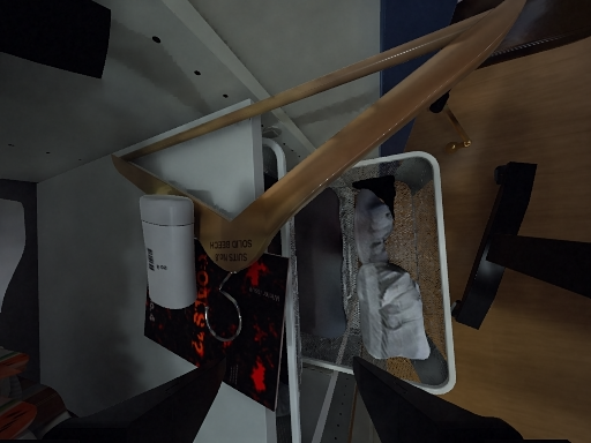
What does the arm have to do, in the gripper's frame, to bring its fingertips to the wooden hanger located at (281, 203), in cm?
0.8 to the left, 11.2 up, 2.6 forward
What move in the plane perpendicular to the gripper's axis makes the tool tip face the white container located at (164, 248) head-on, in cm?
11.5 to the left, 7.3 up
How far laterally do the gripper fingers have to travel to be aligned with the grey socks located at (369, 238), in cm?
17.1 to the right
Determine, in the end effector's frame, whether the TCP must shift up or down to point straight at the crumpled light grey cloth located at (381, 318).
down
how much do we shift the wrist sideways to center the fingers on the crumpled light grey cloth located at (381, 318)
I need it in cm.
18.6 to the right
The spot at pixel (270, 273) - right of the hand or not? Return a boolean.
false
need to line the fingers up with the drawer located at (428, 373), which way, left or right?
right
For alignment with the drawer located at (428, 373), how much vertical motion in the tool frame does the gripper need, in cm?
19.8 down
